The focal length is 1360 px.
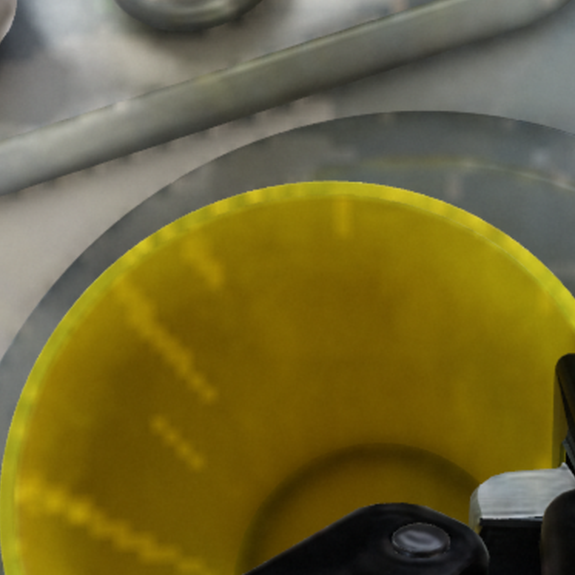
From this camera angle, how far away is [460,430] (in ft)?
0.748

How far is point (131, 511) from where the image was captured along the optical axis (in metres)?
0.201

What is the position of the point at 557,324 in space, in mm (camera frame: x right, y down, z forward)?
(34, 5, 170)

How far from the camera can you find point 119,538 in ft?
0.645

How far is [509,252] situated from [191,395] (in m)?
0.060

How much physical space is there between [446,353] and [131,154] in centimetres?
9.1

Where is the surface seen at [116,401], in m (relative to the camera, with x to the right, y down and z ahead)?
(-0.024, 0.016, 0.191)

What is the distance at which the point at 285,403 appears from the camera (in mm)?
226

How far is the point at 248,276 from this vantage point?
0.631 ft

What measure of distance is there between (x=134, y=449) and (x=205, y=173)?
0.259 feet

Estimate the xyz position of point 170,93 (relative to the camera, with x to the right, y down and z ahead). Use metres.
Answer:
(-0.022, -0.037, 0.257)

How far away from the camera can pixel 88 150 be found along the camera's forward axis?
0.265 m

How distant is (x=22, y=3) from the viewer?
26.8 centimetres

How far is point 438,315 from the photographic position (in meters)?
0.197

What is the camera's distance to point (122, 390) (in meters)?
0.191

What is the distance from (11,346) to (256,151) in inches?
2.34
